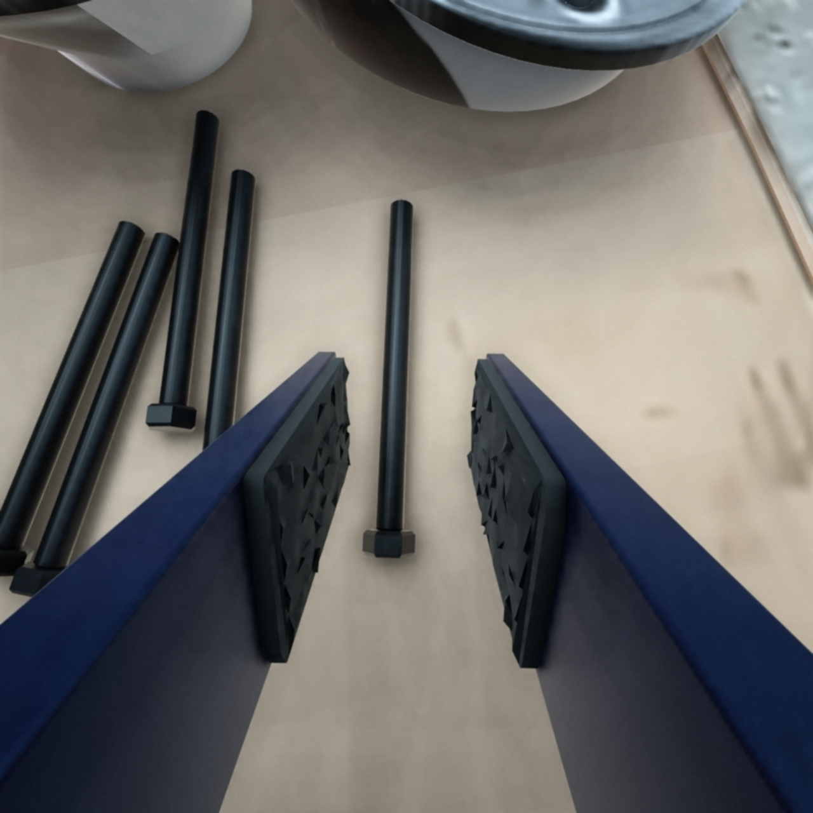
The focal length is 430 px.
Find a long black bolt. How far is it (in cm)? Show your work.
Location: (397, 340)
Edge pixels: (388, 557), (406, 200)
Size in the image = √((406 - 388)² + (557 - 200)²) = 357 px
True size ≈ 9.8 cm
Distance from the camera = focal length × true size / size in the image = 430 × 9.8 / 357 = 11.8 cm
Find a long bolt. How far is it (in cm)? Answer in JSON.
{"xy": [224, 348], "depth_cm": 11.4}
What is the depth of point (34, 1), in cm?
8.4
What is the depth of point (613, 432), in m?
0.117
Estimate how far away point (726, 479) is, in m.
0.114
